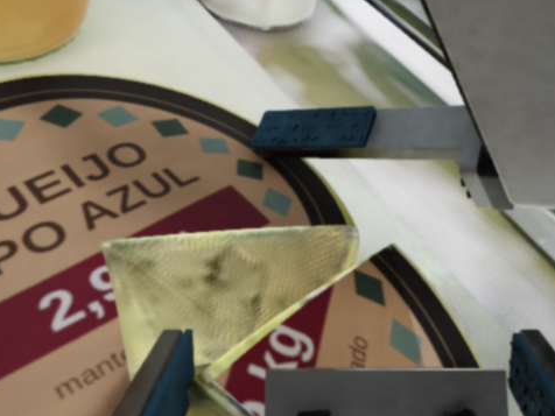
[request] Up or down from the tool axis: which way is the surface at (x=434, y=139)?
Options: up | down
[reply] up
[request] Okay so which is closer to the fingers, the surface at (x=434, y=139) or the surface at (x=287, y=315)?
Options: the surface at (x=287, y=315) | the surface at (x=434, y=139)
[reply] the surface at (x=287, y=315)
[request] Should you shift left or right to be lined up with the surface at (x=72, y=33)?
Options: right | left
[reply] left
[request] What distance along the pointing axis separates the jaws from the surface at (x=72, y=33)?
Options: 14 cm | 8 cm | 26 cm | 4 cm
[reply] 26 cm
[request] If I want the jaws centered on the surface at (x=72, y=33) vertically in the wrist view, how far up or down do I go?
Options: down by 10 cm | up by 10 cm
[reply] up by 10 cm
